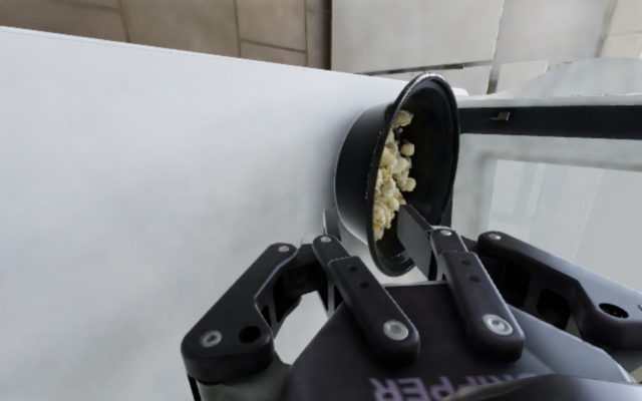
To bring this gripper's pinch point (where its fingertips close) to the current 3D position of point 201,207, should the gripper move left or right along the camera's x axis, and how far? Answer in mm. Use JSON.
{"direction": "left", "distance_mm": 96}

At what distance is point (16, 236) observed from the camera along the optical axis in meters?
0.11

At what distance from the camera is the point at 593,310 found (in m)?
0.08

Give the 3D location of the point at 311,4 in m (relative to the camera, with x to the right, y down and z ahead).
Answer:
(-0.038, -0.787, 1.101)

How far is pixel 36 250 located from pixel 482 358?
16.1 cm

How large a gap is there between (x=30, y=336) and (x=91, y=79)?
0.361ft

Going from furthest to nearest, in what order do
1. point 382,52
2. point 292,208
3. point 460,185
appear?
1. point 382,52
2. point 460,185
3. point 292,208

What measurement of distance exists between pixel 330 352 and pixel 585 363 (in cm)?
6.0

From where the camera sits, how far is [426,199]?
32.0 cm

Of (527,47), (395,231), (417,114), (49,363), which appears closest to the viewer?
(49,363)

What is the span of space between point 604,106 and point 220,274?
14.14 inches

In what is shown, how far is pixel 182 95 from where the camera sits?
13.8 cm

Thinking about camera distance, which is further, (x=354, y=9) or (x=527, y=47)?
(x=354, y=9)

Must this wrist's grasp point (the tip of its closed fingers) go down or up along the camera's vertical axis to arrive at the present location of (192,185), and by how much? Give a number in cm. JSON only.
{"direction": "up", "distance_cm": 2.0}

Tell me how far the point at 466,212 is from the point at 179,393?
0.38 metres

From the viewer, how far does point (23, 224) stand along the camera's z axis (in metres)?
0.11

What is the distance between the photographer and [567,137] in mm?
279

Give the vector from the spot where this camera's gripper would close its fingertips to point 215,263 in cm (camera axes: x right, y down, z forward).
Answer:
(-9.4, 2.7, 0.3)

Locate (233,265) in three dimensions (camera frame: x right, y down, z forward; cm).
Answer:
(-5.8, 4.3, 18.2)

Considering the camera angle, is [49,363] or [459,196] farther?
[459,196]

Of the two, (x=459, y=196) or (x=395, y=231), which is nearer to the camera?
(x=395, y=231)

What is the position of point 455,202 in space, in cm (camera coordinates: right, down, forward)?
(19.3, 0.2, 39.2)

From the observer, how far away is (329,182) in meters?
0.24

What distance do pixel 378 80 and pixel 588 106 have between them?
7.83 inches

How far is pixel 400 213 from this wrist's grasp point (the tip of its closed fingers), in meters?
0.02

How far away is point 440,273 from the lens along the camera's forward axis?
0.334 ft

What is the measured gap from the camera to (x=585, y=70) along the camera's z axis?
265mm
